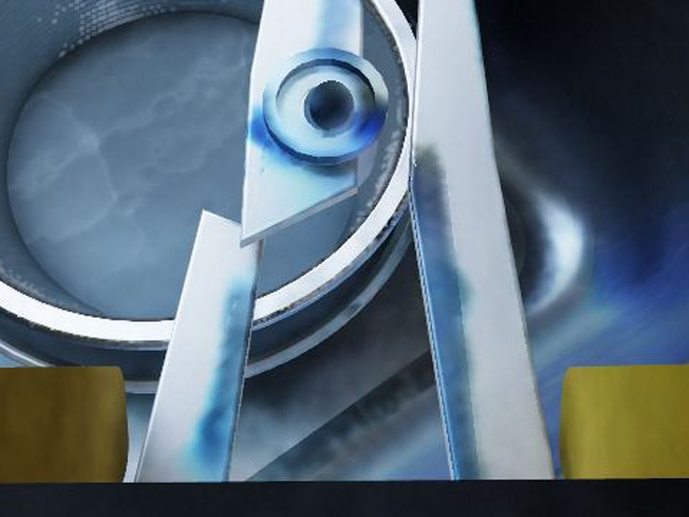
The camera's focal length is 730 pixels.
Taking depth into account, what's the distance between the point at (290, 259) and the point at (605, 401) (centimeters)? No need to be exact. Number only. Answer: 22
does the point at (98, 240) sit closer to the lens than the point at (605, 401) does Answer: No
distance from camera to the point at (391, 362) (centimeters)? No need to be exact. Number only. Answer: 34
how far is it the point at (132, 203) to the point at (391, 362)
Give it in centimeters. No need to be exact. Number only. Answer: 14
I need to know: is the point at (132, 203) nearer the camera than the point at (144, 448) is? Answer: No
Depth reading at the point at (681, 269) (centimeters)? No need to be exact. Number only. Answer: 27
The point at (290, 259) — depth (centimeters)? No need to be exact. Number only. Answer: 30
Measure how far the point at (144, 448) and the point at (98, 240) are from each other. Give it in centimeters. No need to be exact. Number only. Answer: 22
